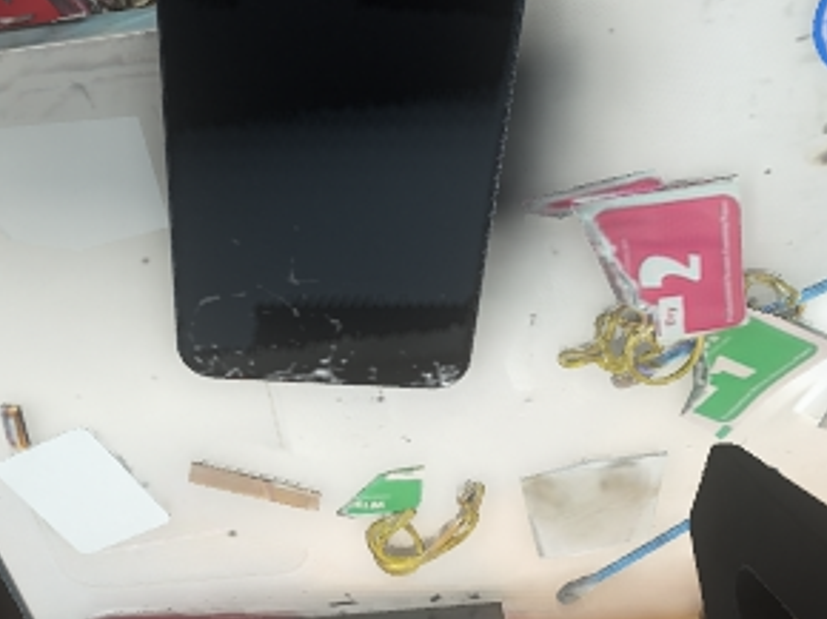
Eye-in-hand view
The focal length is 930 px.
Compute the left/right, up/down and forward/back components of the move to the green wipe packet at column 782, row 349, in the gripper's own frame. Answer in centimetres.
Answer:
right by 11.0; down by 6.7; forward by 11.2
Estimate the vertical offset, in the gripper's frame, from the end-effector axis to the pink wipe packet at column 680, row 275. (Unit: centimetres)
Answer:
down by 4.0
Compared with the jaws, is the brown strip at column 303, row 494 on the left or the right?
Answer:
left
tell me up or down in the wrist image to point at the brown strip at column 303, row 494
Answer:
down
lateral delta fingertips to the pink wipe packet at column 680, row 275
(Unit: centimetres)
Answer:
right by 7.7
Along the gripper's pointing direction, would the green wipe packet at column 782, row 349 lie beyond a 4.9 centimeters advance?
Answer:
Yes
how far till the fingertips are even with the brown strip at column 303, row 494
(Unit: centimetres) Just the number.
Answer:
11.5
